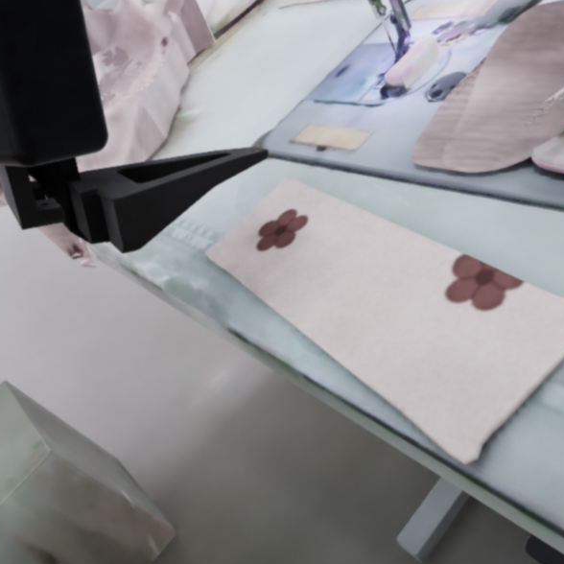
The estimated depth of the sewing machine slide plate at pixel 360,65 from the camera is 40.1 centimetres.
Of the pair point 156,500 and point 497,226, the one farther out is point 156,500.
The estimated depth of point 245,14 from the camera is 61.1 centimetres.
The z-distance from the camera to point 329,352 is 23.2 centimetres.
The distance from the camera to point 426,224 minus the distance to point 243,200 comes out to -9.7 centimetres.
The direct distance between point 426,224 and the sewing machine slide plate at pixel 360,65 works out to 18.7 centimetres.
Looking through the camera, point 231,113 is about 45.9 centimetres away.
